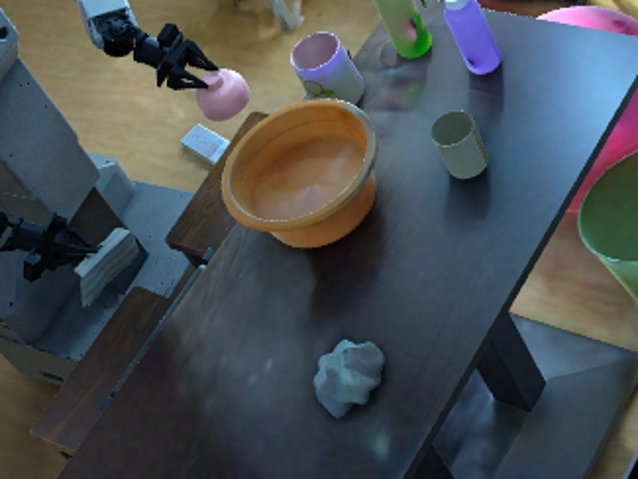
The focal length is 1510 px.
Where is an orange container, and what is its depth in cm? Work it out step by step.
Pixel: (287, 171)
Endpoints: (300, 102), (300, 246)
Apparent size = 246 - 102 = 144 px
Real size: about 27.5 cm
Distance = focal length * real size / apparent size = 1510 * 27.5 / 144 = 288.4 cm
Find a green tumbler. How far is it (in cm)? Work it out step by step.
Pixel: (456, 152)
Endpoints: (444, 113), (476, 176)
Apparent size = sqrt((476 - 444)^2 + (176 - 113)^2) = 71 px
Real size: about 12.4 cm
Distance = focal length * real size / apparent size = 1510 * 12.4 / 71 = 263.7 cm
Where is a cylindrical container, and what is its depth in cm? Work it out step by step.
Pixel: (317, 52)
Endpoints: (302, 85), (351, 60)
Apparent size = sqrt((351 - 302)^2 + (85 - 60)^2) = 55 px
Real size: about 10.4 cm
Distance = focal length * real size / apparent size = 1510 * 10.4 / 55 = 285.5 cm
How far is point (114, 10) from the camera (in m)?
3.088
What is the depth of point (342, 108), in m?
2.745
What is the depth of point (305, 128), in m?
2.809
